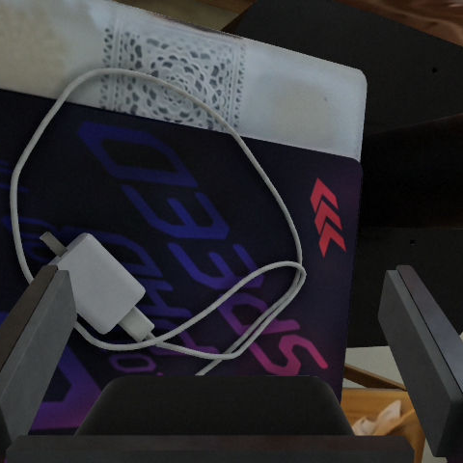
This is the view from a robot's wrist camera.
How far does the white charger plug at (103, 303) sit from the gripper fingertips?
=> 18.3 cm
How far away along the pointing direction is the white charging cable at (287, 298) from the gripper fingertips?
=> 19.8 cm
So how far away from us is the point at (213, 115) in this picture?
=> 34.6 cm
How far is it, along the gripper's heading, from the fingertips to the point at (204, 347)?
=> 16.3 cm
tcp to the point at (258, 263) along the approach axis, how far
=> 20.8 cm
Operator question: how far should I jog the arm left/right and up/down to center on the white charging cable?
=> 4.5 cm right, 14.9 cm down
For this frame, decide whether the end effector is aligned with the point at (258, 263) to within 5 cm. (Y/N)
=> N
wrist cam says up or down from the gripper's centerline for the point at (204, 347)?
=> down
